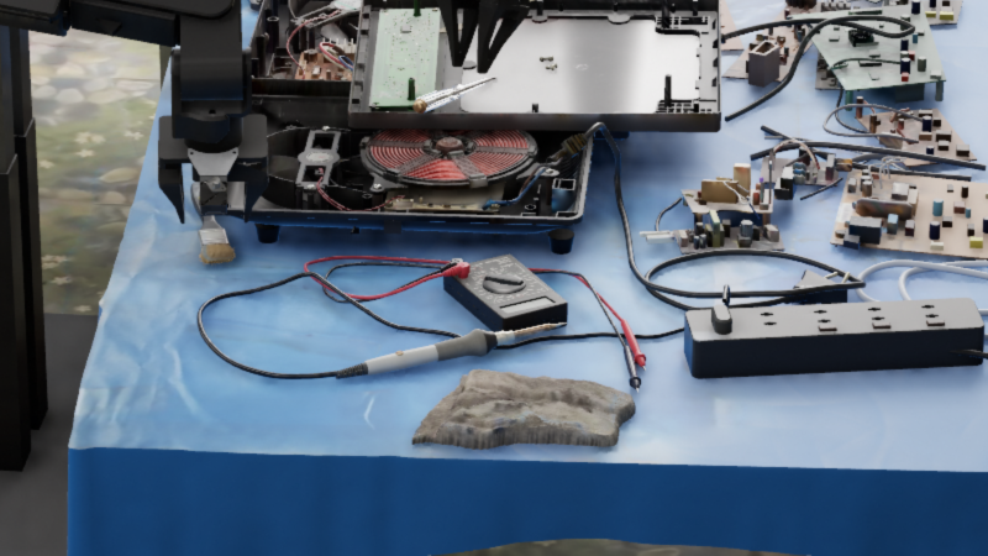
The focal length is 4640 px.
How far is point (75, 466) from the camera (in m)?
4.139
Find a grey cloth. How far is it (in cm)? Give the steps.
Location: (519, 408)
Edge pixels: (432, 409), (636, 409)
Span in pixels = 636 - 432 = 204 px
Actual span ≈ 18.3 cm
Depth = focal length × actual span / span in pixels = 4640 × 18.3 / 204 = 416.2 cm
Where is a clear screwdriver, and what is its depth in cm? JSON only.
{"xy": [432, 101], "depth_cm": 456.9}
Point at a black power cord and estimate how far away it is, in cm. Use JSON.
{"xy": [807, 289], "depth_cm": 430.8}
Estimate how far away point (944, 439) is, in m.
4.132
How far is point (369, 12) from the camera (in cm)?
480.7
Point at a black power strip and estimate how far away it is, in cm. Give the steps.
Location: (725, 336)
Edge pixels: (684, 342), (984, 328)
Span in pixels = √((984 - 684)² + (342 - 328)²) = 300 px
Actual span ≈ 27.5 cm
Depth = focal length × actual span / span in pixels = 4640 × 27.5 / 300 = 425.3 cm
